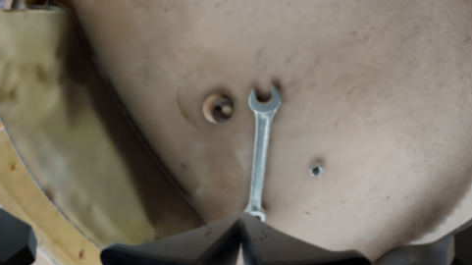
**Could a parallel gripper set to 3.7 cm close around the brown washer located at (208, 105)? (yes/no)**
yes

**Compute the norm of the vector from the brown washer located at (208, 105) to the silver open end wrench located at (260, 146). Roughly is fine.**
Roughly 6 cm.

